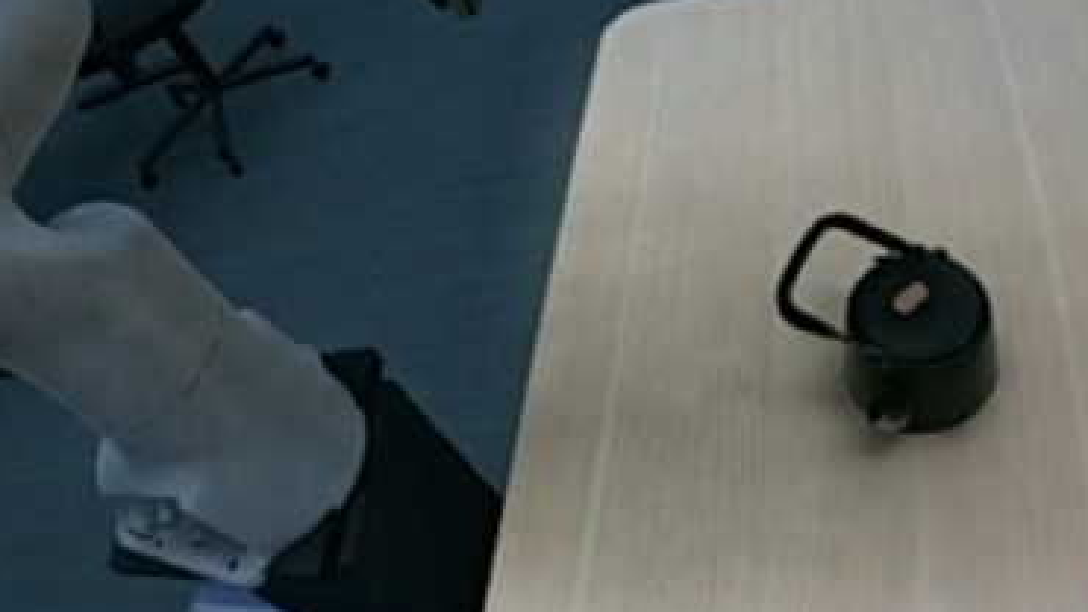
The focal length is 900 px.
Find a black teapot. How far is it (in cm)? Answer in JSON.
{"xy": [915, 392], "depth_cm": 45.0}
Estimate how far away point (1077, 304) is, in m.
0.49
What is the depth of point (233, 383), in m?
0.48
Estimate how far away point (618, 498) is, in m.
0.52
